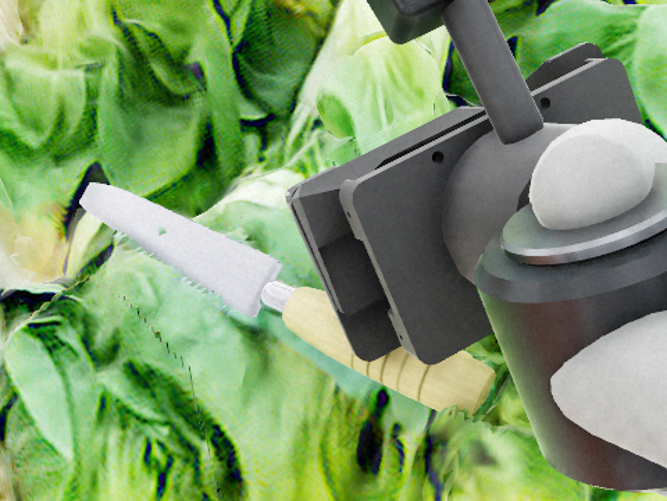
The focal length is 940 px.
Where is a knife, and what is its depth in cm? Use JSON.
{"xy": [400, 373], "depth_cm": 33.9}
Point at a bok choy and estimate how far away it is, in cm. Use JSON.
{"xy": [96, 405], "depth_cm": 35.6}
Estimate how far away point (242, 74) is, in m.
0.479
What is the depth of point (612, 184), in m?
0.184
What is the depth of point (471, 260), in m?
0.281
